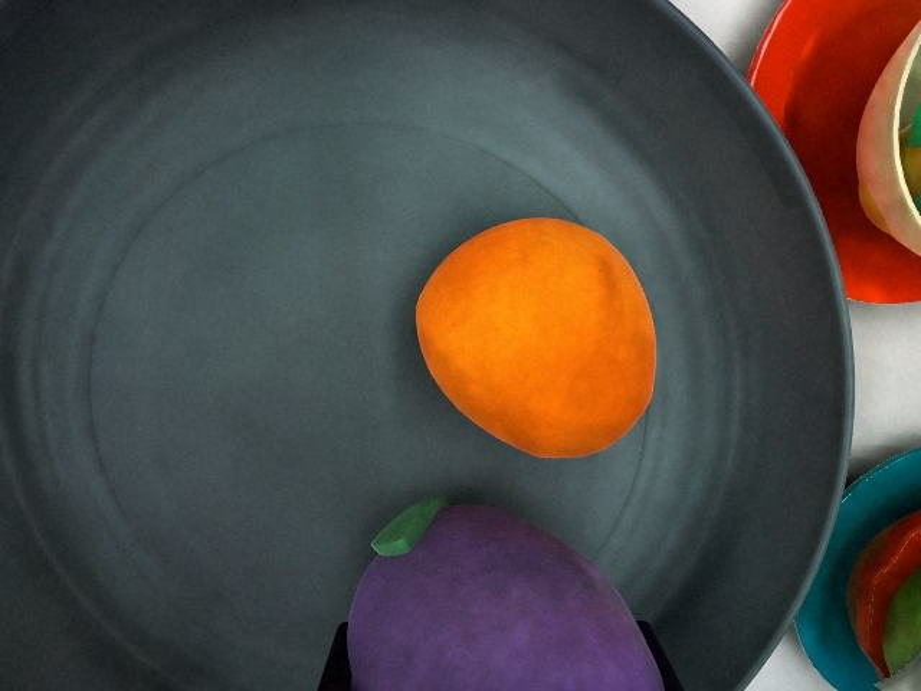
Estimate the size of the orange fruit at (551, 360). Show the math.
Real size ~ 5.5 cm
Opposite edges: (486, 230), (597, 451)
Size in the image = sqrt((597 - 486)**2 + (451 - 230)**2) = 247 px
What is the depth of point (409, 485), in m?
0.148
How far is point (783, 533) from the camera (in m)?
0.127
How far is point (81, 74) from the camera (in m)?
0.116
